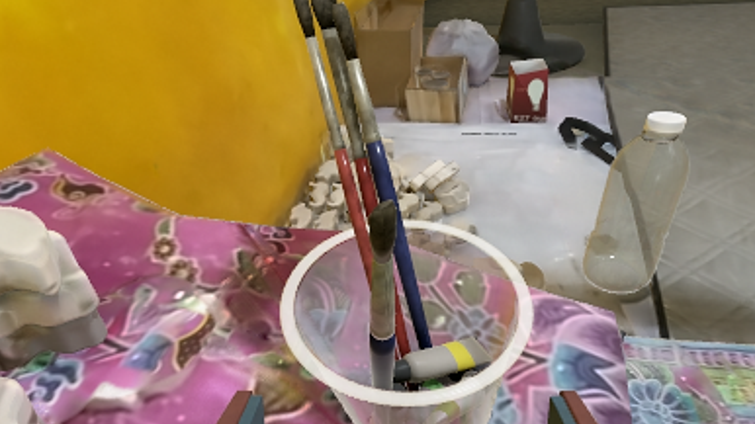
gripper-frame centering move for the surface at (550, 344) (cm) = 6.7 to the right, 2.6 down
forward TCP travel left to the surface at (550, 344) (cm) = 8.0
